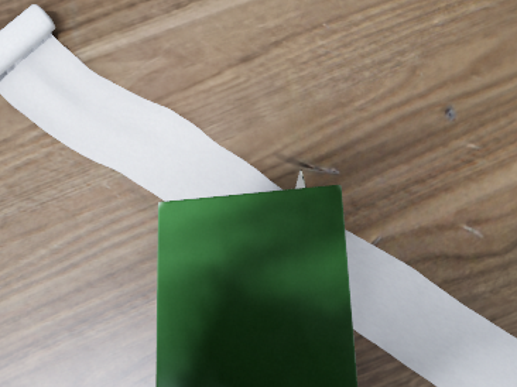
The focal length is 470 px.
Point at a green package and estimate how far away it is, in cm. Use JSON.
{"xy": [290, 358], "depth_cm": 12.8}
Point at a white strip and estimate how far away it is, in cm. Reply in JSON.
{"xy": [9, 67], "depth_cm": 28.4}
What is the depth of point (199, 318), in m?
0.13
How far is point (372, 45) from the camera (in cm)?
30.3
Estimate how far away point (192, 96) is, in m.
0.29
